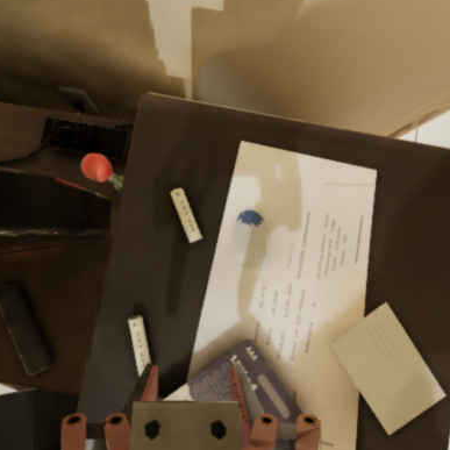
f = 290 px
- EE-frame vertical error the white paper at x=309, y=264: 2.7 inches up
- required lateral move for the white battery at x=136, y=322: left
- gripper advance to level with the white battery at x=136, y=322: 1.1 inches
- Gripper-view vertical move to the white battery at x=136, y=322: up
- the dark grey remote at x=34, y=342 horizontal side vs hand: left
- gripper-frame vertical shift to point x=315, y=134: 6.9 inches up
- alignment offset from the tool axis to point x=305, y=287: 3.4 inches right and 2.0 inches up
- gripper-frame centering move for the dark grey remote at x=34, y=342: 9.6 inches left and 2.9 inches down
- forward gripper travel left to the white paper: 1.5 inches
